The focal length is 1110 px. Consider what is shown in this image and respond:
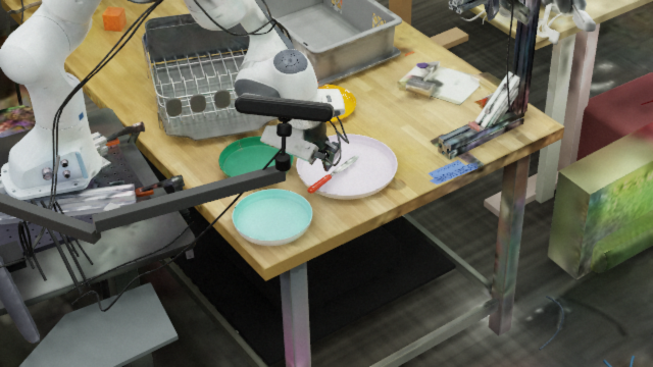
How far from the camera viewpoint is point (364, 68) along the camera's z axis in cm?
302.8

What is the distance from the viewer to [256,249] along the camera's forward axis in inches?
97.54

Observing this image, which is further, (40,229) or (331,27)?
(331,27)

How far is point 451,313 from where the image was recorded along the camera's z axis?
3314 mm

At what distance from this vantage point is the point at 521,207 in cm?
295.7

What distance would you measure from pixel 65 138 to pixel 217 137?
480 millimetres

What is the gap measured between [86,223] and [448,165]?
3.515ft

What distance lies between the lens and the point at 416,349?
9.954 ft

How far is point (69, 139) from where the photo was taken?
241.4 centimetres

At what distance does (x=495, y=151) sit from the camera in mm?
2744

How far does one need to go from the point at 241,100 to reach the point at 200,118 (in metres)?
0.92

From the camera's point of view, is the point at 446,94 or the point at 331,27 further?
the point at 331,27

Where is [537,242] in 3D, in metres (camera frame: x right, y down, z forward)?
(0.676, 0.188, 3.557)

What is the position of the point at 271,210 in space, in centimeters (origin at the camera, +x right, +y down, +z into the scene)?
(-12.7, 6.3, 257.8)

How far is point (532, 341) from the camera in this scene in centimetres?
322.0

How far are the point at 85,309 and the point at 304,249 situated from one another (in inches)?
19.48

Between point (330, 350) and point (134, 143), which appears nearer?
point (134, 143)
